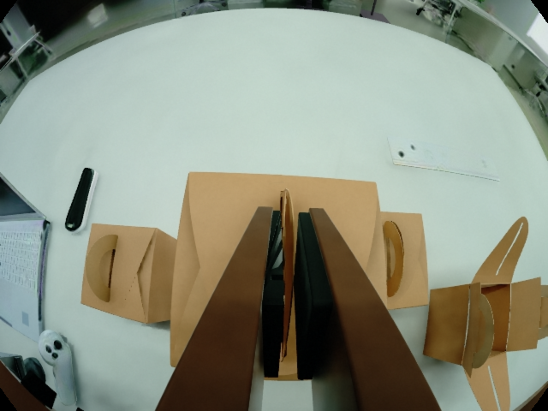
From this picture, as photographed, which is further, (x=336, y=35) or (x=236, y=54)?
(x=336, y=35)

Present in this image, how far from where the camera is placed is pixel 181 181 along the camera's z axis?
0.31 meters

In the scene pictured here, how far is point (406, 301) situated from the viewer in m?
0.17

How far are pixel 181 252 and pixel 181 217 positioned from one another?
0.054 ft

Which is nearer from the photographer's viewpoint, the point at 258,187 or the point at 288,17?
the point at 258,187

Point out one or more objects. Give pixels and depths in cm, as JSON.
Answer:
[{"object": "white handheld controller", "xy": [58, 342], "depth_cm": 18.5}, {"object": "brown paper box", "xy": [448, 347], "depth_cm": 17.2}]

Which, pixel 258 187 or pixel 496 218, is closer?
pixel 258 187

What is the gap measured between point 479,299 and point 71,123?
2.618 ft

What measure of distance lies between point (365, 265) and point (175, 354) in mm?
89

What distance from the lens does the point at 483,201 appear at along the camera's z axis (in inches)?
11.54

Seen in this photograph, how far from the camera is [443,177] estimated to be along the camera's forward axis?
31.0 centimetres

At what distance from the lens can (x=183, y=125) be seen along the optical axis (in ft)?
1.15

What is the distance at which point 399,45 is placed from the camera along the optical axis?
18.68 inches

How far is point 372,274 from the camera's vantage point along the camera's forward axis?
9.1 centimetres

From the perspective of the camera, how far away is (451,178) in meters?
0.31

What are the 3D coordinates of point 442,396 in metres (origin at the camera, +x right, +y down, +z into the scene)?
(0.249, 0.281, 0.181)

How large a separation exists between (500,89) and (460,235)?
0.75 metres

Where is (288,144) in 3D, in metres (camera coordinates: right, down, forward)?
(0.021, -0.092, 0.331)
